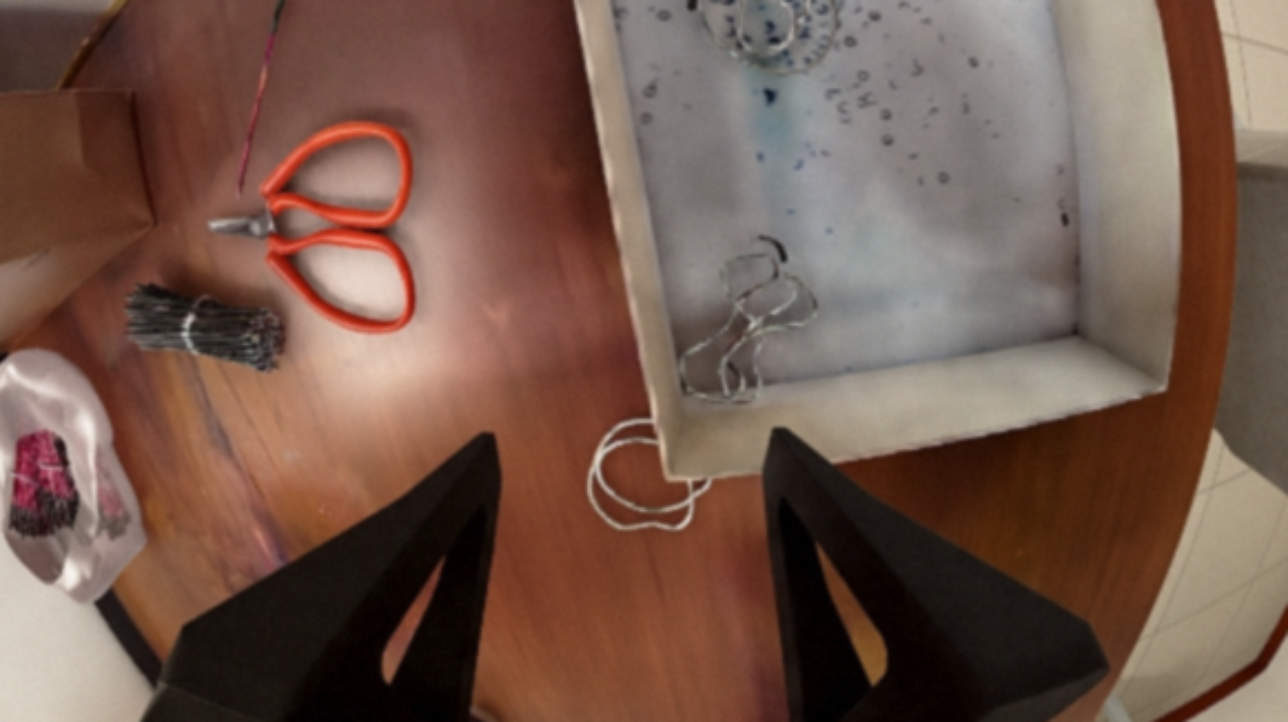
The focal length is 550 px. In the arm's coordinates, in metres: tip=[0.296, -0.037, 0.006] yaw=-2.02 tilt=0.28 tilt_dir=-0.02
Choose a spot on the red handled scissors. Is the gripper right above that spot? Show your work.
Red handled scissors: pixel (280, 264)
Going straight down, the gripper lands at: (659, 344)
Offset right in the picture ~ -0.149 m
Offset up in the picture ~ 0.026 m
Picture right, in the arm's axes = (cos(yaw), sin(yaw)) = (cos(-2.02), sin(-2.02)) = (-0.434, -0.901)
Picture up, in the arm's axes = (-sin(yaw), cos(yaw)) = (0.901, -0.434)
Move = offset right * picture right + offset up * picture up = -0.149 * (-0.434, -0.901) + 0.026 * (0.901, -0.434) = (0.088, 0.123) m
New position = tip + move = (0.296, -0.037) + (0.088, 0.123) = (0.384, 0.086) m
Length of the move = sqrt(0.088**2 + 0.123**2) = 0.151 m
Lined up (within 0.02 m)? 0.151 >= 0.02, so no
